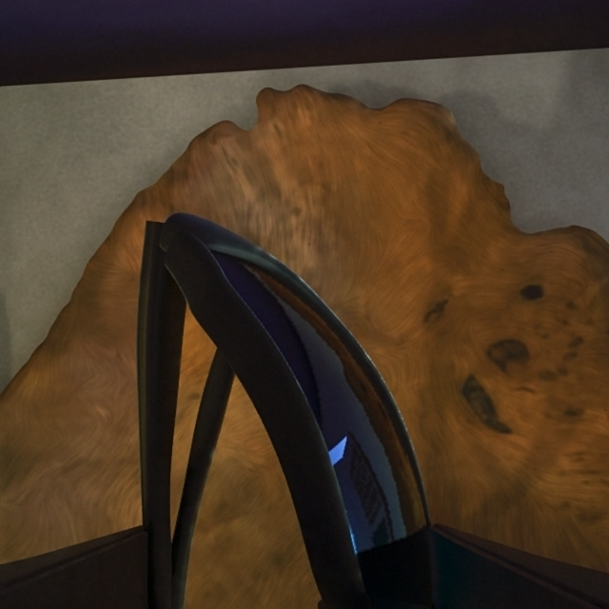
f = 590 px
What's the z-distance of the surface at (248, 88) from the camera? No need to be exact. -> about 26 cm
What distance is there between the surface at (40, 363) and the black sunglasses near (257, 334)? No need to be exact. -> about 18 cm
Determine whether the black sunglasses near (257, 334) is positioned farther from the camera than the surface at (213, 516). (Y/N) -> N
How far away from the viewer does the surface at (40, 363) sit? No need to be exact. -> about 23 cm
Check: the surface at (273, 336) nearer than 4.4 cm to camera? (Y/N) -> N
